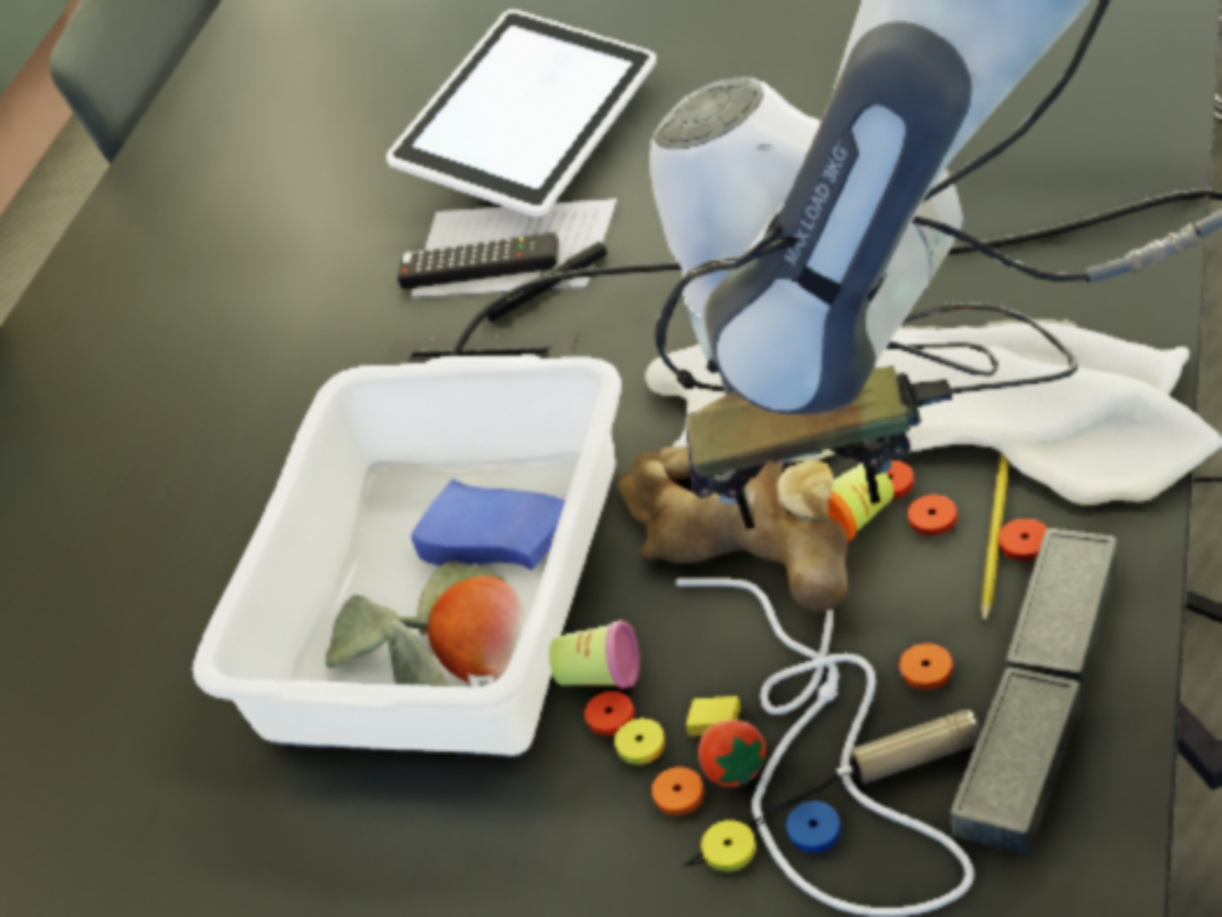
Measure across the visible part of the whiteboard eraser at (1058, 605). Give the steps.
Real span: about 5.4 cm
Edge pixels: (1024, 596), (1103, 617)
Span in the image = sqrt((1103 - 1024)^2 + (617 - 596)^2) = 82 px
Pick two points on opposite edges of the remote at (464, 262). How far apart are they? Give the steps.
Real span: about 16.3 cm
Edge pixels: (398, 272), (558, 249)
Span in the image = sqrt((558 - 398)^2 + (272 - 249)^2) = 162 px
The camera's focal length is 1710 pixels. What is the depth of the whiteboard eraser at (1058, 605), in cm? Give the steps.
Depth = focal length * real span / span in the image = 1710 * 5.4 / 82 = 112.6 cm
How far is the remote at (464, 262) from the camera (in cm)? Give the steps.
Depth = focal length * real span / span in the image = 1710 * 16.3 / 162 = 172.1 cm
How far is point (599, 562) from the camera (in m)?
1.38
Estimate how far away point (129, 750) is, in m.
1.39
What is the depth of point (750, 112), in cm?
97.5
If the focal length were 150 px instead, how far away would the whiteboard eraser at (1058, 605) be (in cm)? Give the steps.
Depth = focal length * real span / span in the image = 150 * 5.4 / 82 = 9.9 cm
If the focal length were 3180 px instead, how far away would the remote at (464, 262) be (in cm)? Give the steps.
Depth = focal length * real span / span in the image = 3180 * 16.3 / 162 = 320.0 cm
